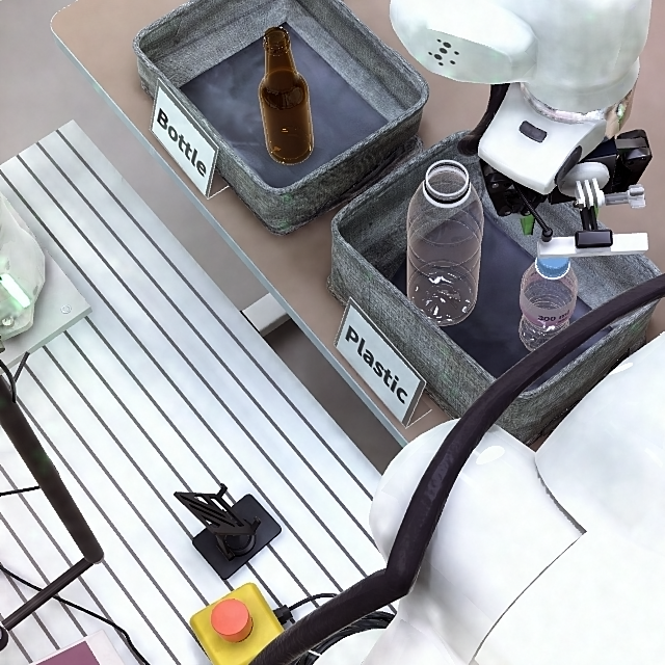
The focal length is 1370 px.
- Work out how far the brown glass bottle at pixel (x=275, y=97) is from the phone stand at pixel (x=242, y=520). Write numbers in words.
- Forty-four centimetres
- What is the distance between the camera and the phone stand at pixel (x=242, y=520)? Write numbers in words.
- One hundred forty-four centimetres
- how far away is the brown glass bottle at pixel (x=275, y=97) from the camera in this shot
Write numbers in words.
- One hundred forty-three centimetres
